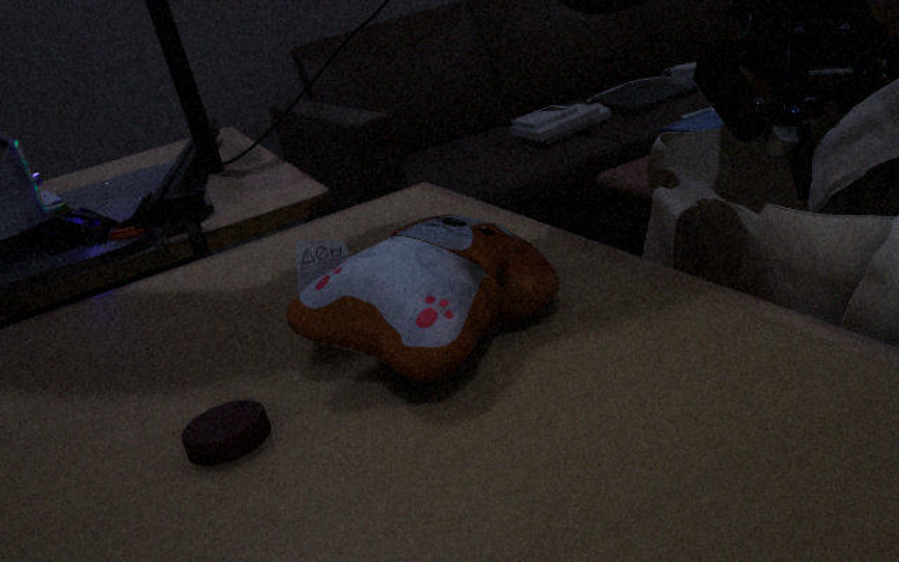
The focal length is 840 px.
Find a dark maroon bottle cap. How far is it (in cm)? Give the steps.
Position in the image: (224, 432)
Edges: (184, 449), (266, 416)
Size in pixels = √((266 − 184)² + (449 − 416)²) = 88 px
Physical size ≈ 3.9 cm
Depth = focal length × physical size / size in pixels = 840 × 3.9 / 88 = 37.2 cm
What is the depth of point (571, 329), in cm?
42.8
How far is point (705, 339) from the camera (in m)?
0.385
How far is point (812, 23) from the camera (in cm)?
49.5
